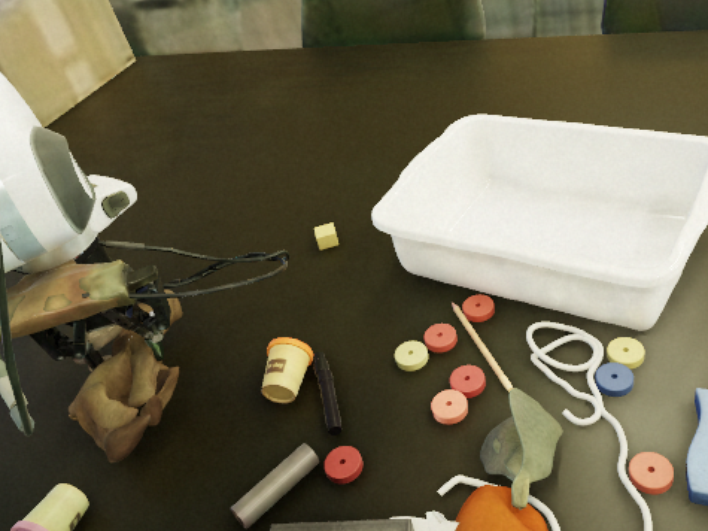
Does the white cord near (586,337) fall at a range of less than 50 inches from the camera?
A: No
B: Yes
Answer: B
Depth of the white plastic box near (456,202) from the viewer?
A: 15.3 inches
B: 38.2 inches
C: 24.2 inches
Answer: B
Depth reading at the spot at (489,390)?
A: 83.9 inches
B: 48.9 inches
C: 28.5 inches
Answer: C
